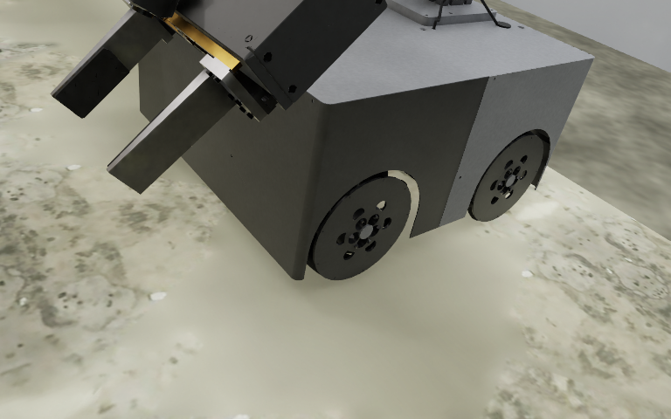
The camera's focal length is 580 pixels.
Pick the farther one: the surface at (216, 48) or the surface at (541, 72).
Answer:
the surface at (541, 72)
Pick the farther one: the surface at (210, 73) or the surface at (467, 68).
Answer:
the surface at (467, 68)
Pick the farther one: the surface at (519, 148) or the surface at (297, 194).
Answer:
the surface at (519, 148)
